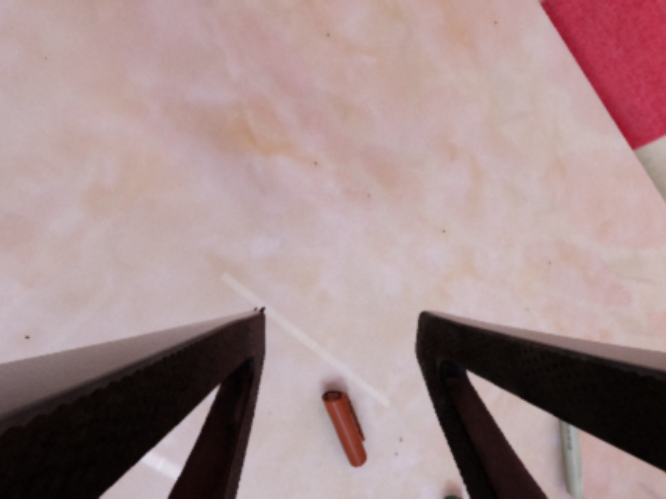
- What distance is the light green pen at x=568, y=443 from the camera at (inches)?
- roughly 8.6 in
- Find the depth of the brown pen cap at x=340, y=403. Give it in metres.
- roughly 0.143 m
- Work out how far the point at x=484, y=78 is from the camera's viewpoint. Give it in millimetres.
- roughly 206 mm
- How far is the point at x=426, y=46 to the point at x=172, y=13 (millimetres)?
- roughly 156 mm
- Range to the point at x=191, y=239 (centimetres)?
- roughly 12.8 cm
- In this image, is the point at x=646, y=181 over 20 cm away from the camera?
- yes
